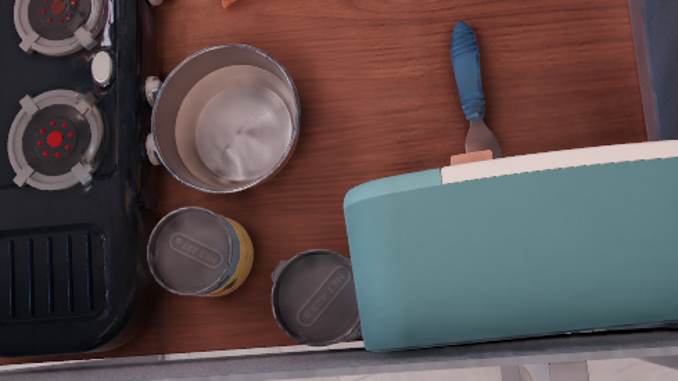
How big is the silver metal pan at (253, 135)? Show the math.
True size ≈ 11.9 cm
Edge pixels: (225, 44), (225, 193)
Apparent size = 193 - 44 = 149 px
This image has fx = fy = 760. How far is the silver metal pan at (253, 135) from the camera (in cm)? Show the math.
Depth = focal length * true size / apparent size = 760 * 11.9 / 149 = 60.7 cm
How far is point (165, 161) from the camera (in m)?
0.582
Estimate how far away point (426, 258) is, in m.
0.438
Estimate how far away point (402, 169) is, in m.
0.606
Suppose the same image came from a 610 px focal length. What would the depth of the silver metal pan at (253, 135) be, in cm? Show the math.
Depth = focal length * true size / apparent size = 610 * 11.9 / 149 = 48.7 cm
